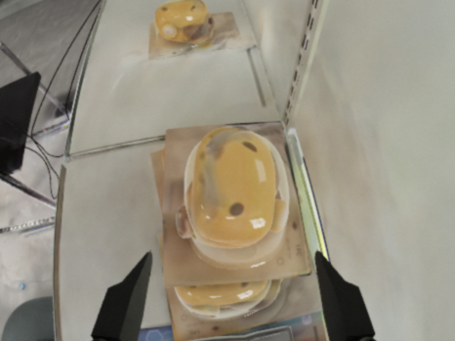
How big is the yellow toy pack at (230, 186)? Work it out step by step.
Actual span ~ 12.5 cm
Opposite edges: (226, 124), (237, 283)
Span in the image = sqrt((237 - 226)**2 + (283 - 124)**2) = 159 px
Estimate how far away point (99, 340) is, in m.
0.092
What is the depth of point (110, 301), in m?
0.113
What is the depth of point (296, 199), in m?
0.258
